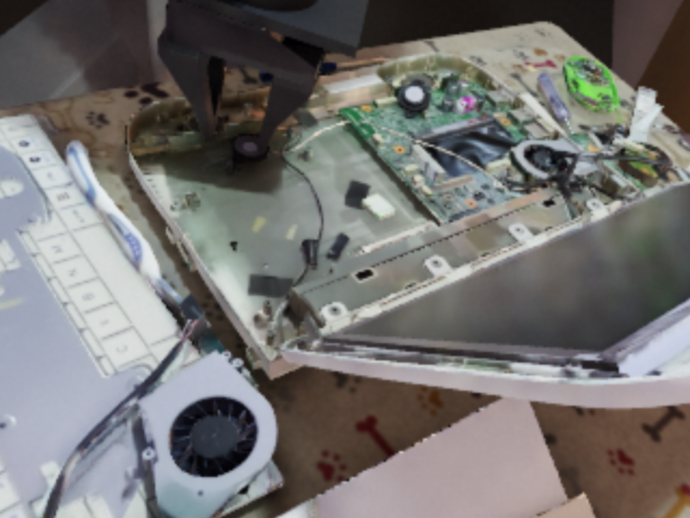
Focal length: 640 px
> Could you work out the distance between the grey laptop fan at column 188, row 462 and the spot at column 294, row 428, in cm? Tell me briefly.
Somewhere around 5.1 cm.
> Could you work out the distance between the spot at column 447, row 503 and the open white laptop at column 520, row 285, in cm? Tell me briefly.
Somewhere around 8.4 cm.
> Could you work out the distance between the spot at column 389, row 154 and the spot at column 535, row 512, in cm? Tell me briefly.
Somewhere around 23.7 cm.
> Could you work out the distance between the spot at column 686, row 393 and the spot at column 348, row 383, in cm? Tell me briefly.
Somewhere around 20.2 cm.
